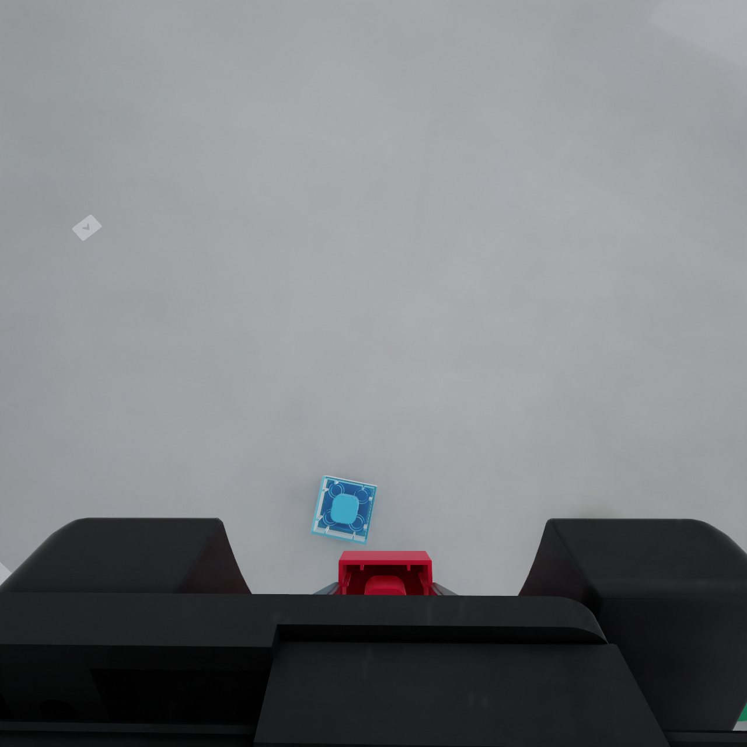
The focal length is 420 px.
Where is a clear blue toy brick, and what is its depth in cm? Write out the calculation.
Pixel: (356, 499)
Opposite edges: (338, 539), (350, 480)
Span in the image = √((350 - 338)² + (539 - 480)²) = 60 px
Physical span ≈ 3.2 cm
Distance = focal length × physical span / span in the image = 420 × 3.2 / 60 = 22.4 cm
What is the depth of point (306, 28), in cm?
34.0
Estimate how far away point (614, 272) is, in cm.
29.4
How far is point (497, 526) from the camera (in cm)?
25.7
